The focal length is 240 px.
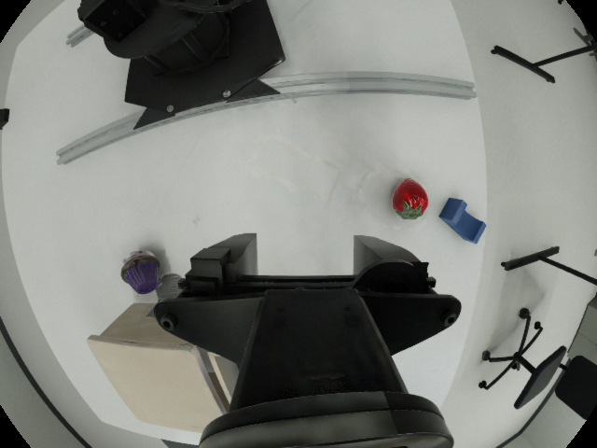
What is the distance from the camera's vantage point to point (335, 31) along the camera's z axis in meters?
0.22

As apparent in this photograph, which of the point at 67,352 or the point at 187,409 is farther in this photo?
the point at 67,352

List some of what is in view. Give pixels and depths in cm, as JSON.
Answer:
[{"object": "red strawberry", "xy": [413, 206], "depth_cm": 22.3}, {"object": "blue block", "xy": [454, 217], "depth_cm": 23.8}, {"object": "purple cupcake", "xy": [132, 273], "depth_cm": 21.8}]

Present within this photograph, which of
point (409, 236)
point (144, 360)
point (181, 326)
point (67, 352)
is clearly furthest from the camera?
point (67, 352)

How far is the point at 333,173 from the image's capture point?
0.829 ft

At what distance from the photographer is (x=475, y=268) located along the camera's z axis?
0.29m

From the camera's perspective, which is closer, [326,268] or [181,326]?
[181,326]

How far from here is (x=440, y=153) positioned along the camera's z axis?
0.828 ft

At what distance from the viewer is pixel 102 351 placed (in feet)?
0.57

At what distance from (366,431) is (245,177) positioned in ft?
0.82

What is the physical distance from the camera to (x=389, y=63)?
22.8 centimetres

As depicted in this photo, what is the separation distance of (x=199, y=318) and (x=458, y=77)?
0.38 meters

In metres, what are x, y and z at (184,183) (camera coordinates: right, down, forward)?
(-0.129, -0.046, 0.247)

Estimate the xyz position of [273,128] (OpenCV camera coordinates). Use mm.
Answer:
(-26, -101, 241)

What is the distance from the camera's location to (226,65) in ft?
0.66

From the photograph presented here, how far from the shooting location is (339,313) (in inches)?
2.13

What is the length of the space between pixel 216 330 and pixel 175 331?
0.051ft

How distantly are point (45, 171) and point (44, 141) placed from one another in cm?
5.1
